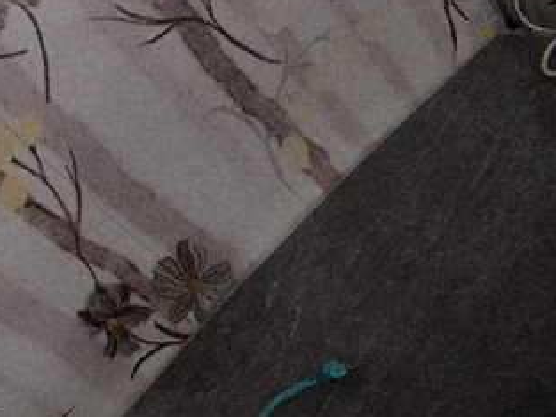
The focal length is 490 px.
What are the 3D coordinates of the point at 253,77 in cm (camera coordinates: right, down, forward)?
(-3.1, -15.7, 56.7)

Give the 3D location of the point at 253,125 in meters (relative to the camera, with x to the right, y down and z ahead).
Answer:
(-0.030, -0.101, 0.581)

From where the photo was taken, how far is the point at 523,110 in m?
0.466

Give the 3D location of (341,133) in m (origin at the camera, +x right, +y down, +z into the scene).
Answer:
(0.080, -0.098, 0.623)

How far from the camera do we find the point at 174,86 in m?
0.536

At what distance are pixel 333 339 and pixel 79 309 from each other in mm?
323

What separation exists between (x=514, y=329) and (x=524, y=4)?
54.7cm

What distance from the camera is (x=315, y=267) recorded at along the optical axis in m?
0.501

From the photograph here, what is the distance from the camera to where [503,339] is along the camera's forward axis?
1.003ft

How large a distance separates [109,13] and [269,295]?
35.9 centimetres

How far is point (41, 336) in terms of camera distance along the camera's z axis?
0.538 m

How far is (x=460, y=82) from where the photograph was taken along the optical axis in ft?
1.899

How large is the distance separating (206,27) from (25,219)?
0.292 metres

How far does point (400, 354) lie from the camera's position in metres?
0.355

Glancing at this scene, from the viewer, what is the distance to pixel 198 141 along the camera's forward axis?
22.12 inches

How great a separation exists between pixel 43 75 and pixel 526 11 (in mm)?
644

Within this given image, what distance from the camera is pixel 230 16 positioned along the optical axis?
53.8 centimetres
